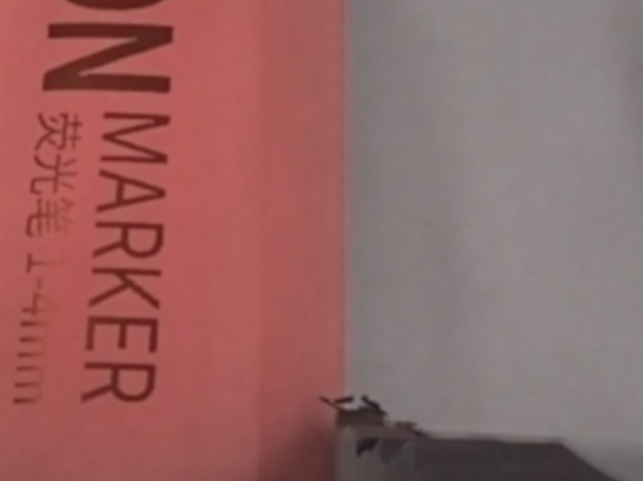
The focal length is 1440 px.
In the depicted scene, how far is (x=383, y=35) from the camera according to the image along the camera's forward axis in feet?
0.43

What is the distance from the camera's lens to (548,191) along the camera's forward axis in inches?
5.04

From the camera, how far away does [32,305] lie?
0.216ft

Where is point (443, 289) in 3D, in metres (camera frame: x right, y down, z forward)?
(0.011, 0.004, 0.125)

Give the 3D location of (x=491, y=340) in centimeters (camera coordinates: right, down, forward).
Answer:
(1.5, 0.9, 12.4)

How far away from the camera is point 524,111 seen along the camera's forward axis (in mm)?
130

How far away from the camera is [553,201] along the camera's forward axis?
0.13 m

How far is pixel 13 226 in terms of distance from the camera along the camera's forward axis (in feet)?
0.22

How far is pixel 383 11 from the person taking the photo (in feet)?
0.43

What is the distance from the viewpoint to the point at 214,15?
0.239 ft

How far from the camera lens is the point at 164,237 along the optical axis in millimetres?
67

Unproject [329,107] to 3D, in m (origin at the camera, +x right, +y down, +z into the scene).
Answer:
(0.000, -0.007, 0.074)

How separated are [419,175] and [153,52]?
5.9 cm

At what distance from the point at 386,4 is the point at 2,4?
0.211 feet
